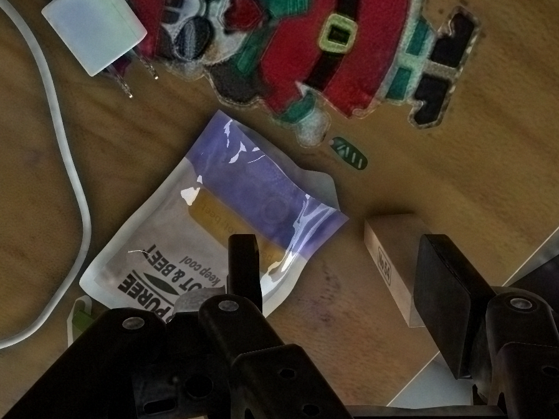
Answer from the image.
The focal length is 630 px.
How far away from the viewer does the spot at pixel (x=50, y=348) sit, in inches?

12.1

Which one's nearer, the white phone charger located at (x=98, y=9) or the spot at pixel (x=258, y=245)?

white phone charger located at (x=98, y=9)

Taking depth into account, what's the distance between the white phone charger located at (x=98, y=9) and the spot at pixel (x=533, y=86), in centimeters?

18.6

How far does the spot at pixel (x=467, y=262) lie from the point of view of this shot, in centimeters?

15.2

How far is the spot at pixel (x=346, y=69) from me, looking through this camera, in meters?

0.271

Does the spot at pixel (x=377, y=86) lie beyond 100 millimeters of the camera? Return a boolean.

true

